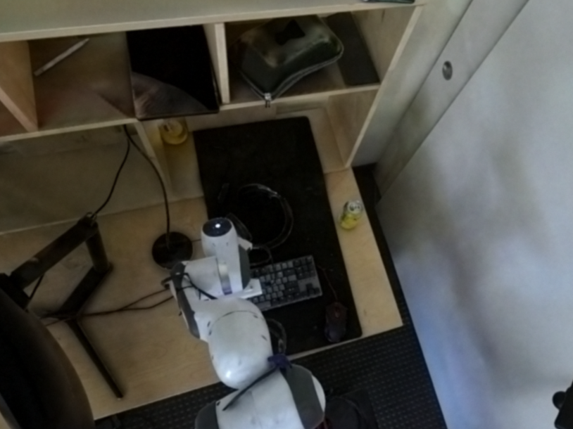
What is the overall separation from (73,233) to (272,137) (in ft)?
2.330

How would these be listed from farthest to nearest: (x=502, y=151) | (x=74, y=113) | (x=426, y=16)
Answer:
(x=426, y=16) → (x=502, y=151) → (x=74, y=113)

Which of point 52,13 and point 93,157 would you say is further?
point 93,157

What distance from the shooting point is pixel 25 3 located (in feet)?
2.531

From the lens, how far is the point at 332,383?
2034 mm

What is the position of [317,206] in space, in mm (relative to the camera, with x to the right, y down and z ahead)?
(113, -26, 1508)

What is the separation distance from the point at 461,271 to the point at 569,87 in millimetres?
811

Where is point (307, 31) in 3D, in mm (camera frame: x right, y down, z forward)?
(54, -406, 1000)

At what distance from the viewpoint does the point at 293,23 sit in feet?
3.292

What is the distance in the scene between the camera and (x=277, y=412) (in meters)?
0.706

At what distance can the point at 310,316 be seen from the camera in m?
1.379

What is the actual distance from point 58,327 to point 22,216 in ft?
1.144

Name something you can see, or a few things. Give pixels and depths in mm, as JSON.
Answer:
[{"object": "flat black tablet", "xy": [167, 81], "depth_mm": 1048}, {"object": "black curved monitor", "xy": [27, 378], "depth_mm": 815}, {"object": "black zipped case", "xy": [274, 51], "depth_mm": 967}]

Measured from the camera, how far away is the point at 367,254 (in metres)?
1.465

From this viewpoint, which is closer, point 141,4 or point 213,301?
point 141,4

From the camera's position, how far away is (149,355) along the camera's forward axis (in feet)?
4.324

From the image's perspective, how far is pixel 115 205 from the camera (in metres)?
1.446

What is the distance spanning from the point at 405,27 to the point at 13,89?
782 millimetres
